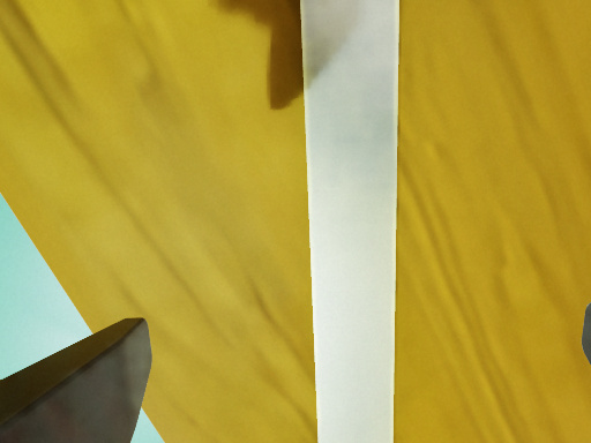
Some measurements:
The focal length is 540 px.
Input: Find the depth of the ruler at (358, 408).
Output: 0.186 m.
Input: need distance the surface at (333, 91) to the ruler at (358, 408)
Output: 0.107 m.
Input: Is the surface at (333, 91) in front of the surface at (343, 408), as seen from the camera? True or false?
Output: True.
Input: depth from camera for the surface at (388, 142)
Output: 0.157 m.
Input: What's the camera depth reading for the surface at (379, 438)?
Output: 0.190 m.
